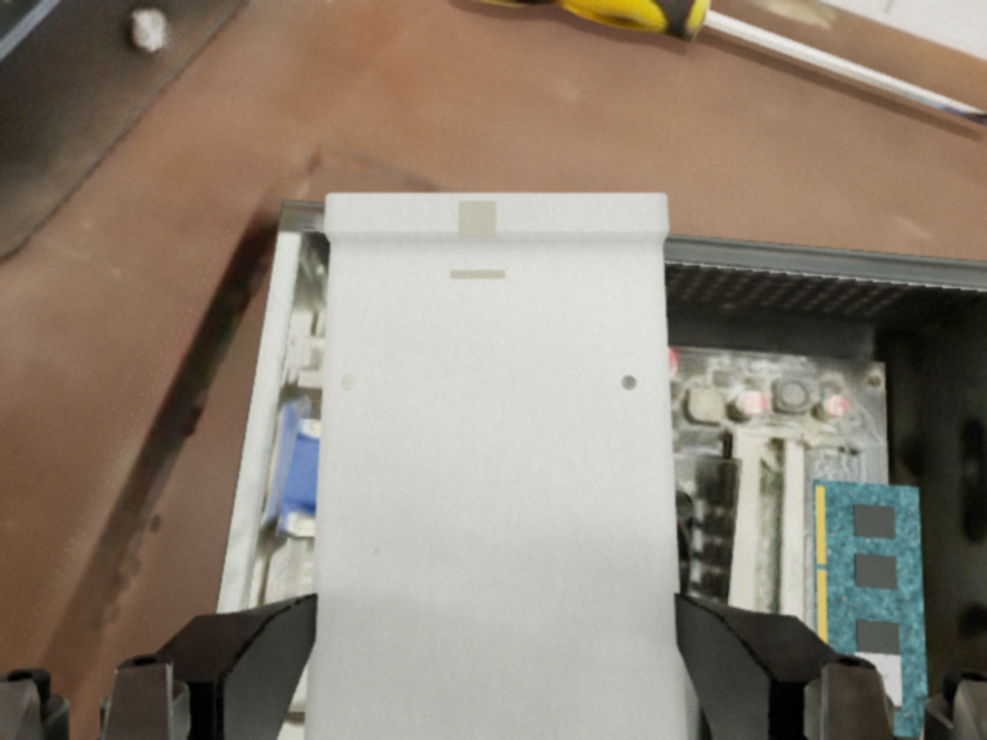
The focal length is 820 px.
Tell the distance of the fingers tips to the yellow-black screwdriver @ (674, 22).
Estimated at 204 mm.

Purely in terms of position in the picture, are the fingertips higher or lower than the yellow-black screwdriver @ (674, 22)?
In the picture, the fingertips appear lower than the yellow-black screwdriver @ (674, 22).

